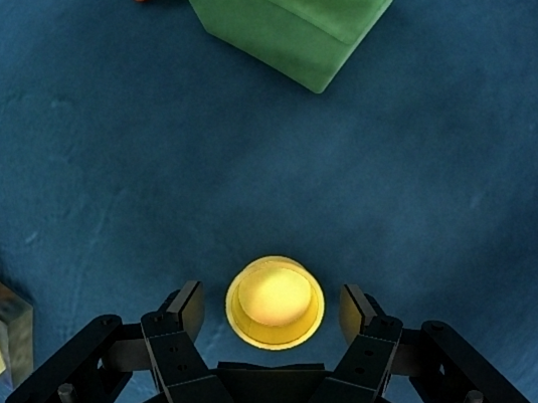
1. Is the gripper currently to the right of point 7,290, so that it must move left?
yes
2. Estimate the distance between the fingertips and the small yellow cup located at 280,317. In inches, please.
0.7 in
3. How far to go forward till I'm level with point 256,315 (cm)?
1.0 cm
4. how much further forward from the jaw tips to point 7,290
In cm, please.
0.8 cm
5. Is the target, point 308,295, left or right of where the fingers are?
right
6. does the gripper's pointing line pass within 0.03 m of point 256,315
yes
